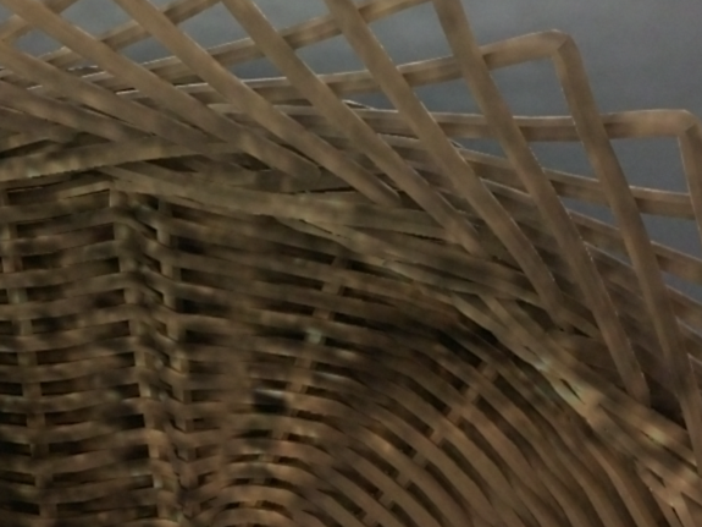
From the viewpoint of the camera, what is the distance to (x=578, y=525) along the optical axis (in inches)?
7.22

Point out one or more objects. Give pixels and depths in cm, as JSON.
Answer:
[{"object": "tan wicker basket", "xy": [455, 446], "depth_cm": 18.8}]

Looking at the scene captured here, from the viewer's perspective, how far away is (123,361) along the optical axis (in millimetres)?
187

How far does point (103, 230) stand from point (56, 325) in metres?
0.017

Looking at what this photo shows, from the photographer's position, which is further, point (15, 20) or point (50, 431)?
point (50, 431)

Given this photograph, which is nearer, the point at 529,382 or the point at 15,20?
the point at 15,20

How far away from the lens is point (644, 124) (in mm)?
130

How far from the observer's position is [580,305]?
170mm

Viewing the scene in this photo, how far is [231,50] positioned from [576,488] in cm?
8.2

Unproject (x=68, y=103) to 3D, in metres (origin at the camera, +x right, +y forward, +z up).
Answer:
(-0.038, 0.169, 0.022)

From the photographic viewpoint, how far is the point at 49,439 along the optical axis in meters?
0.187

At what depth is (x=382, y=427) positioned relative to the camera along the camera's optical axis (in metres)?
0.187

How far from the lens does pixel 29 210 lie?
17.8cm

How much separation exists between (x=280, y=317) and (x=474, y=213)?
3.3 cm

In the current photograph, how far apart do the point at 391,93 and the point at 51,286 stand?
70mm

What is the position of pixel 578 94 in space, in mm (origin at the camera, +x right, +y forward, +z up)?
(23, 129, 17)

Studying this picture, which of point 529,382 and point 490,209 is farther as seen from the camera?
point 529,382

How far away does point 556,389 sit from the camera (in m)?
0.179
